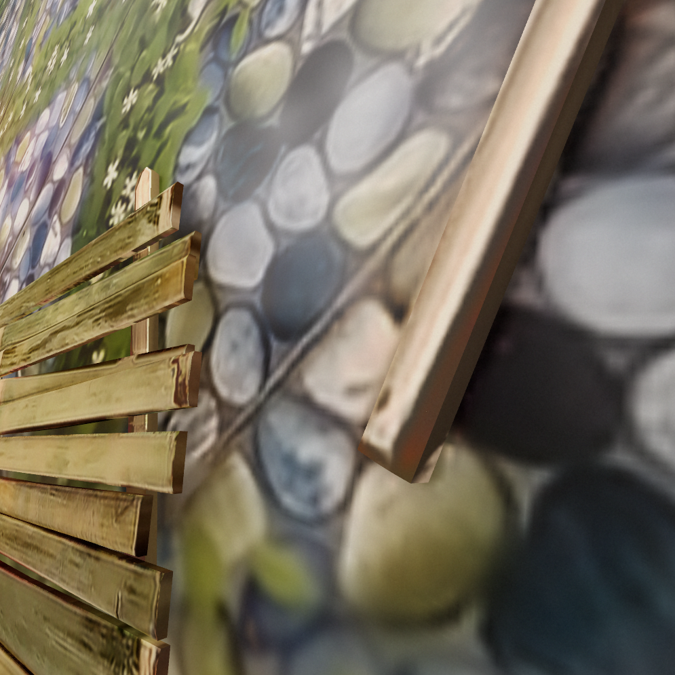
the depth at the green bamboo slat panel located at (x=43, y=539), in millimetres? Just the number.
210
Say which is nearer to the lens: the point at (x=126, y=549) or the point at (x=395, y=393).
point at (x=395, y=393)
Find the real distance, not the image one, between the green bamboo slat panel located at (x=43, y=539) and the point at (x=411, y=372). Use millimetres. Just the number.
220
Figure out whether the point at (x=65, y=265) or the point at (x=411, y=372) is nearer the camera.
point at (x=411, y=372)
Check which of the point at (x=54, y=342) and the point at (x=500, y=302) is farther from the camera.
point at (x=54, y=342)
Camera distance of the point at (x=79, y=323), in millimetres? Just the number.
240
